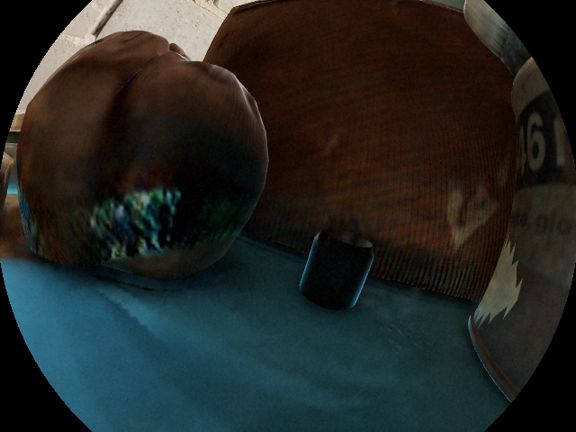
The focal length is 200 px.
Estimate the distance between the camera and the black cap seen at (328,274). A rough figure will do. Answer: Approx. 3 inches.
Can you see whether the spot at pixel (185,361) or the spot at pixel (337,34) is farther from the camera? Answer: The spot at pixel (337,34).
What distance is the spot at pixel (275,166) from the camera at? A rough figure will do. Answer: Approx. 5 inches.
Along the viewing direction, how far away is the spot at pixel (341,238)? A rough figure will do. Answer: Approx. 3 inches.
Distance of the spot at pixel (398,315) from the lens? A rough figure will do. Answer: Approx. 3 inches.
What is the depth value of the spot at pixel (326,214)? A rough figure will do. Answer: Approx. 5 inches.
